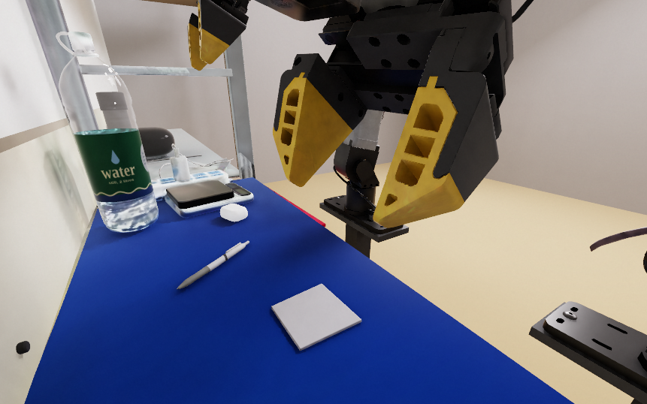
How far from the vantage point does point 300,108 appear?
0.169 meters

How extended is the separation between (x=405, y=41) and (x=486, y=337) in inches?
58.01

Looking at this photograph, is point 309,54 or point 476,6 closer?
point 476,6

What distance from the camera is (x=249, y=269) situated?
1.363 ft

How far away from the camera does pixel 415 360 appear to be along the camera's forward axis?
0.274 m

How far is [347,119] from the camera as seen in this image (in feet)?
0.661

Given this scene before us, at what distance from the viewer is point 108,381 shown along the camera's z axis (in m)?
0.242

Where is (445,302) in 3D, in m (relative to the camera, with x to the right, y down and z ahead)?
(0.634, 0.531, 1.456)

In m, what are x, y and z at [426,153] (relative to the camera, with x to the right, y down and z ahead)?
(0.048, -0.022, 0.133)

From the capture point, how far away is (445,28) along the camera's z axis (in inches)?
4.51

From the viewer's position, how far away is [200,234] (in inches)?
20.65

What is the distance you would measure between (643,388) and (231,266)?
0.466 meters

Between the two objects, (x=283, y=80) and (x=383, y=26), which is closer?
(x=383, y=26)

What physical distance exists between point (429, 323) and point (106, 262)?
0.495m

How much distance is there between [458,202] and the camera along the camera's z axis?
13.3 centimetres

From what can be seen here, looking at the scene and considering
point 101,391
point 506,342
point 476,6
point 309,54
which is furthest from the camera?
point 506,342

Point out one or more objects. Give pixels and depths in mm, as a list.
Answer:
- white square [307,316]: 321 mm
- clear plastic water bottle [98,101]: 440 mm
- small white earbud charging case [234,210]: 577 mm
- digital scale [201,195]: 631 mm
- charger [176,164]: 706 mm

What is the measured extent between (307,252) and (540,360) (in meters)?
1.264
